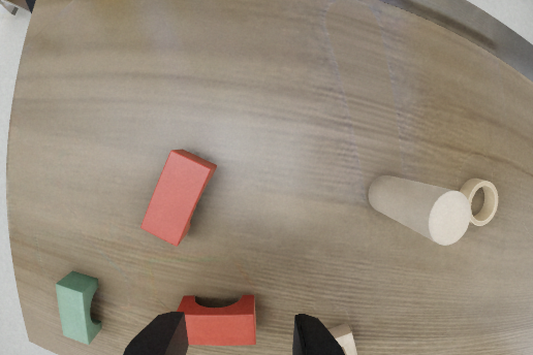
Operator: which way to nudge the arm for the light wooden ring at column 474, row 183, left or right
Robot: right
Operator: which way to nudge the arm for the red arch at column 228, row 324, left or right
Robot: left
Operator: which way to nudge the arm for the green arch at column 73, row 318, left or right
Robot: left
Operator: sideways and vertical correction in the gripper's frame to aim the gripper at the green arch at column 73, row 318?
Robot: 6.1 inches left; 2.1 inches down
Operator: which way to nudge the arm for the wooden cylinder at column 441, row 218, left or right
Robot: right
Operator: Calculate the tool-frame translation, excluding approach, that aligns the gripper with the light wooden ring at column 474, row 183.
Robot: 7.8 inches right; 2.6 inches up
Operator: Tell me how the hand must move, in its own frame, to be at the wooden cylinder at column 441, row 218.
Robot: 4.1 inches right; 2.2 inches up; 0.4 inches forward
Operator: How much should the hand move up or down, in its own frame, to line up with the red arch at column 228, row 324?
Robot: 1.7 inches down
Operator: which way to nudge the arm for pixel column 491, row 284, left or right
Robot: right
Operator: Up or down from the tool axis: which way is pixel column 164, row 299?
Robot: down
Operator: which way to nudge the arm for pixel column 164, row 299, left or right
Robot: left
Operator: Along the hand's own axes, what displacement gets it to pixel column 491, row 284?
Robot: 10.4 inches right; 1.8 inches down; 3.9 inches forward
